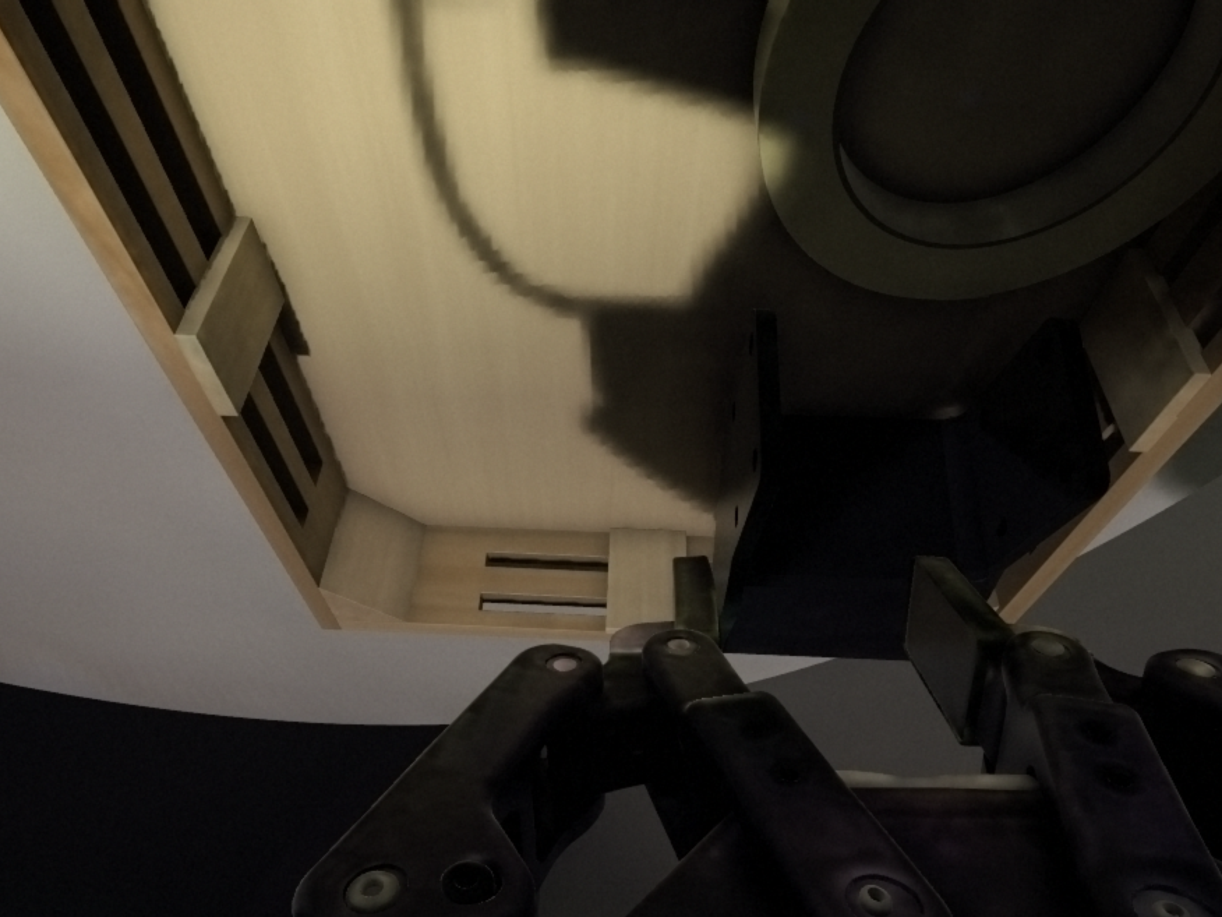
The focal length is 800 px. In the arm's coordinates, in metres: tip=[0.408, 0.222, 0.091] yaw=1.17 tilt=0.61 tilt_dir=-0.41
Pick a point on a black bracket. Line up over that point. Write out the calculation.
Black bracket: at (784, 528)
Going straight down, the gripper lands at: (764, 256)
Offset right in the image ≈ 0.012 m
Offset up in the image ≈ -0.074 m
Image right, in the arm's axes = (cos(yaw), sin(yaw)) = (cos(1.17), sin(1.17)) = (0.390, 0.921)
Image up, in the arm's axes = (-sin(yaw), cos(yaw)) = (-0.921, 0.390)
Move = offset right × image right + offset up × image up = 0.012 × (0.390, 0.921) + (-0.074) × (-0.921, 0.390) = (0.073, -0.018) m
New position = tip + move = (0.408, 0.222) + (0.073, -0.018) = (0.481, 0.204) m
Distance to move = √(0.073² + (-0.018)²) = 0.075 m
Already lined up (within 0.02 m)? 0.075 ≥ 0.02, so no
